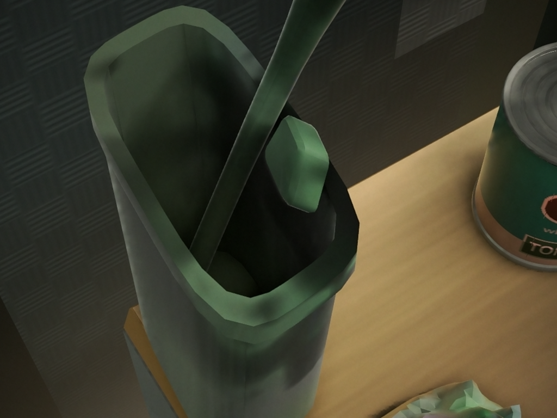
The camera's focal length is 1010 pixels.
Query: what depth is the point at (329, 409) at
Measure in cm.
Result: ~32.0 cm
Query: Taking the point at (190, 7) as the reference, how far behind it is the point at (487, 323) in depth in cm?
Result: ~5.8 cm
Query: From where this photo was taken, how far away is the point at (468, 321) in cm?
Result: ~33.6 cm
